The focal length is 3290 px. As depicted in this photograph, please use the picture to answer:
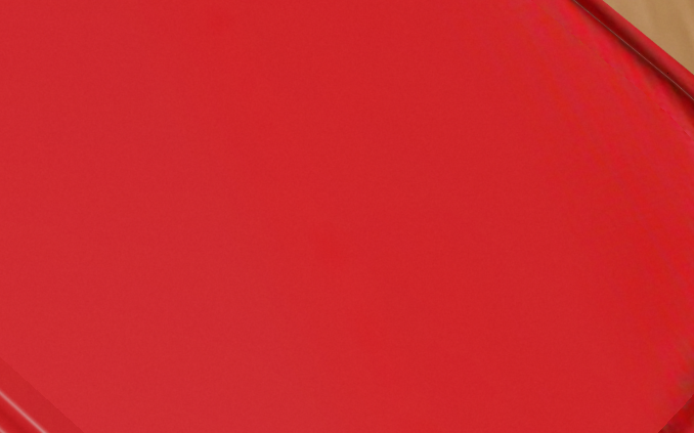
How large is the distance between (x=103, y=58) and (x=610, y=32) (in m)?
0.075

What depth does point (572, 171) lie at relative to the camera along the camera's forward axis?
475 mm

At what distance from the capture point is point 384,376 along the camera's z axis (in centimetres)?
45.8

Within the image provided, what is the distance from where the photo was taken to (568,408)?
0.458 m

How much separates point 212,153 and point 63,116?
0.86 inches

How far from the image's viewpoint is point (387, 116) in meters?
0.476

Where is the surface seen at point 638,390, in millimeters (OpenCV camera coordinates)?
(41, 24, 461)

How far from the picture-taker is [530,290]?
0.466 m

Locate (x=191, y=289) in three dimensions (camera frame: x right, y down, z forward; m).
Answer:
(-0.022, 0.010, 0.461)

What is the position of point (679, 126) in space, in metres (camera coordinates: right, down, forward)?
(0.048, -0.013, 0.480)

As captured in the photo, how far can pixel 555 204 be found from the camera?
47.2cm

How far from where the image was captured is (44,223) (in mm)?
463

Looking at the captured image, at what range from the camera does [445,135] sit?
47.5 centimetres

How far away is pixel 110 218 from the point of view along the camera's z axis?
0.464 meters

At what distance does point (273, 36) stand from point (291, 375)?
2.11 inches

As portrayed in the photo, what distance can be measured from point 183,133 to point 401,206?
1.30 inches

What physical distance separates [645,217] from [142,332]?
75mm

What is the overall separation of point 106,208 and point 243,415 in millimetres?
37
